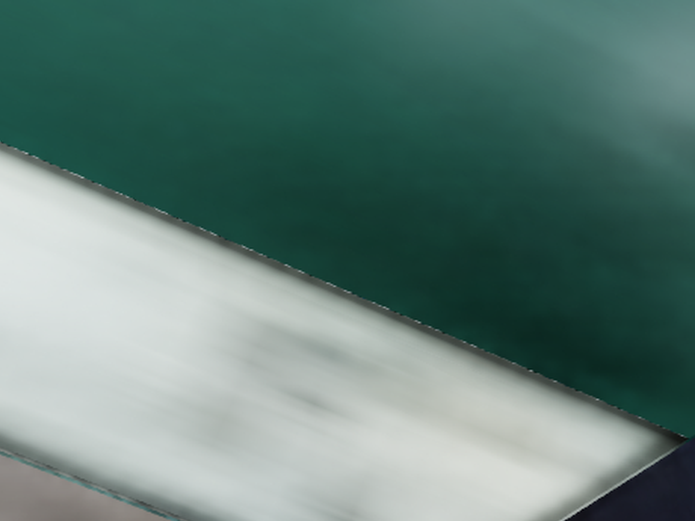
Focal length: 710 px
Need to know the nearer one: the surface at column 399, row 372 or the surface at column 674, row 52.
The surface at column 399, row 372.
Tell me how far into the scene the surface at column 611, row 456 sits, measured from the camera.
14.1 centimeters.
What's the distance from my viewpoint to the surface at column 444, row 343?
14.2 centimeters.
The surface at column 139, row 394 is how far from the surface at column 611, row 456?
9.1 centimeters.
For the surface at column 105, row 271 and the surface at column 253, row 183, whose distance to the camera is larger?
The surface at column 253, row 183.
